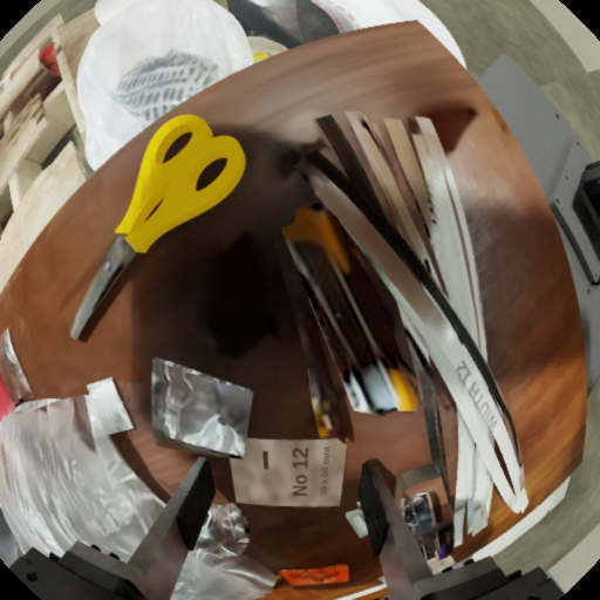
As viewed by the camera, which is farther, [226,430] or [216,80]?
[216,80]

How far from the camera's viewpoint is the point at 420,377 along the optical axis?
11.9 cm

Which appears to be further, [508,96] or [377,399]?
[508,96]

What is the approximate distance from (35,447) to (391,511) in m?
0.182

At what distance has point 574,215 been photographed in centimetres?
24.1

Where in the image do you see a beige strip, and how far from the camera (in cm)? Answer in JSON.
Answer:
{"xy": [386, 181], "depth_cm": 11.0}

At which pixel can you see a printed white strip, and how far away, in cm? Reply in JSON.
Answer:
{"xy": [478, 393], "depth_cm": 11.0}

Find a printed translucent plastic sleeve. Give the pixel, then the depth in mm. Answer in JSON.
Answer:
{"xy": [294, 484], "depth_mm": 124}

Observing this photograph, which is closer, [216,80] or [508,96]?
[508,96]

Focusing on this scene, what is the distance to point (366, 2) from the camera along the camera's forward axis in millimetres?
269

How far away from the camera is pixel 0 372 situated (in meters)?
0.121

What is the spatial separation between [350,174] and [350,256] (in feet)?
0.134

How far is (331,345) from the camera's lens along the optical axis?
0.105 meters

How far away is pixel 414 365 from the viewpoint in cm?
11.9

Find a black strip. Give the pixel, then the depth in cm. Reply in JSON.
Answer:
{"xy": [476, 356], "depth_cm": 11.0}

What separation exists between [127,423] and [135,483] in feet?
0.124

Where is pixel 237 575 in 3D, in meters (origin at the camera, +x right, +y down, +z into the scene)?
(-0.045, 0.196, 0.119)

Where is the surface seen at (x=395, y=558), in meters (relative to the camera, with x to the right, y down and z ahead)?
(0.033, 0.090, 0.060)

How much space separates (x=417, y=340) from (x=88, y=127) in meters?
0.537

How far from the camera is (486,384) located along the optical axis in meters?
0.115

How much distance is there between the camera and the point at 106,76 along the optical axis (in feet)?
0.872
